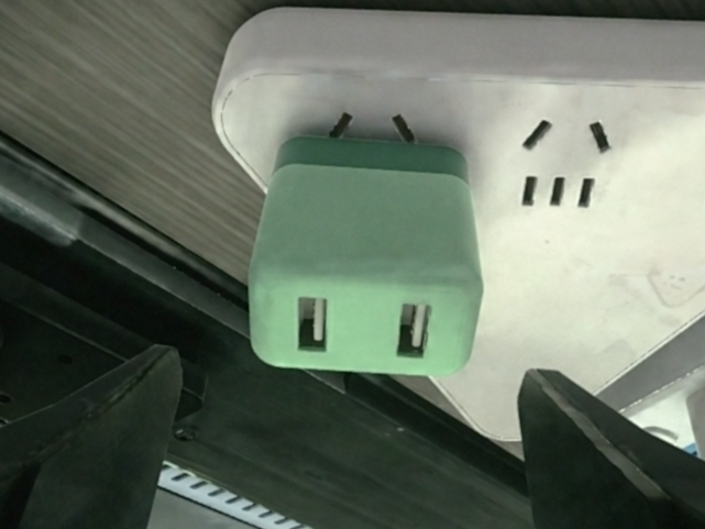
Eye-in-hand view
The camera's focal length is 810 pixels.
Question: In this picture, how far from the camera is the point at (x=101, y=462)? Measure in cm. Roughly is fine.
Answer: 11 cm

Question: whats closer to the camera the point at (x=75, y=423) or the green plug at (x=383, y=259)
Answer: the point at (x=75, y=423)

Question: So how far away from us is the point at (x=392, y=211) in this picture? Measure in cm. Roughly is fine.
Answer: 15 cm

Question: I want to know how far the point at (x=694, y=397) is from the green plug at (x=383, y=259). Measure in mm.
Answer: 154 mm

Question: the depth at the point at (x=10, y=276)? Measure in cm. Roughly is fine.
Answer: 24 cm

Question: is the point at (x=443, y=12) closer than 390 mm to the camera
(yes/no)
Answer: yes

